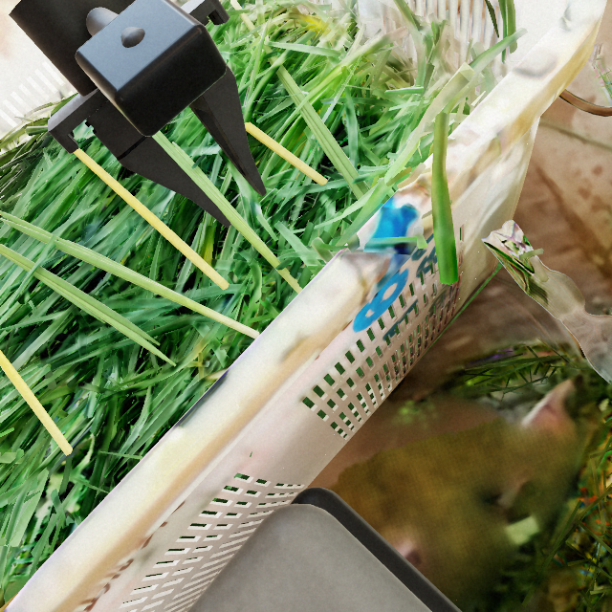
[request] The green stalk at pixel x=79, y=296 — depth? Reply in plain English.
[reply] The green stalk at pixel x=79, y=296 is at a depth of 448 millimeters.
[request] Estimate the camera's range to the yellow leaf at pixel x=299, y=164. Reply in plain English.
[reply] The yellow leaf at pixel x=299, y=164 is at a depth of 441 millimeters.
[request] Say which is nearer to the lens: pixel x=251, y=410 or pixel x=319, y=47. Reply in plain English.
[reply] Of pixel x=251, y=410 and pixel x=319, y=47, nearest the camera position is pixel x=251, y=410.
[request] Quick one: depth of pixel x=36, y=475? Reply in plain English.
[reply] Pixel x=36, y=475 sits 439 millimeters from the camera.
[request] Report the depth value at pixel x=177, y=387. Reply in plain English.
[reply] The distance between the lens and pixel x=177, y=387 is 444 millimeters.
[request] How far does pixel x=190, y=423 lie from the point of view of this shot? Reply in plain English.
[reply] Pixel x=190, y=423 lies at roughly 276 millimeters from the camera.
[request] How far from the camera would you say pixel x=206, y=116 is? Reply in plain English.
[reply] Along the camera's viewing axis, pixel x=206, y=116 is 331 millimeters out.
